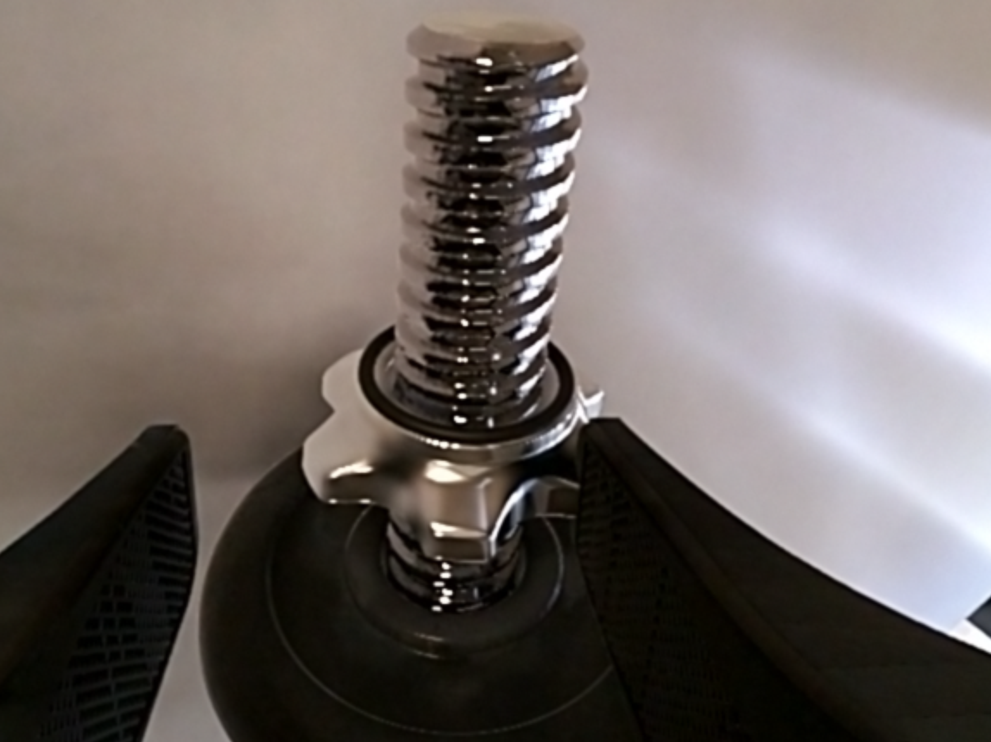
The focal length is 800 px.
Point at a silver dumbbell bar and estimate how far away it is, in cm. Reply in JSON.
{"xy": [486, 147], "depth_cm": 9.9}
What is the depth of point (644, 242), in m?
0.205
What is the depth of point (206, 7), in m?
0.130
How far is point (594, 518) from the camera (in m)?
0.114
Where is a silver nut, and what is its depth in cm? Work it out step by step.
Pixel: (363, 439)
Opposite edges: (335, 411), (576, 470)
Apparent size = √((576 − 335)² + (470 − 411)²) = 248 px
Real size ≈ 3.9 cm
Depth = focal length × real size ÷ apparent size = 800 × 3.9 ÷ 248 = 12.6 cm
